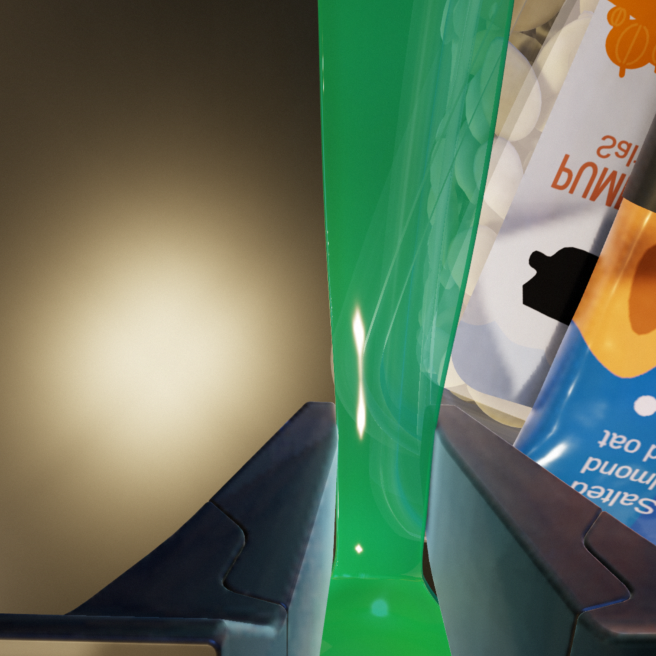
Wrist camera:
From this vantage point, how far off is the spot at pixel 7,515? Answer in mm. Looks like 245 mm.
Give the range difference of the spot at pixel 108,391 relative to the spot at pixel 520,580. Answer in mm. The gap is 156 mm.
Which is nearer to us in this shot, the spot at pixel 556,188 or the spot at pixel 85,145? The closer one is the spot at pixel 556,188.
What's the z-distance of the spot at pixel 118,426 from the camera? Answer in mm. Roughly 232 mm from the viewpoint.
Estimate the distance that separates the spot at pixel 118,426 and the spot at pixel 108,391. Answer in mm. roughly 12 mm
Length of the straight line joining the spot at pixel 7,515 and the spot at pixel 520,580? Answer in mm. It comes to 212 mm.
How long would a straight line from the spot at pixel 556,188 to the spot at pixel 85,145 be? Answer in mm. Close to 119 mm.
Give the depth of the spot at pixel 27,355 relative to the camera. Answer in mm. Approximately 223 mm.
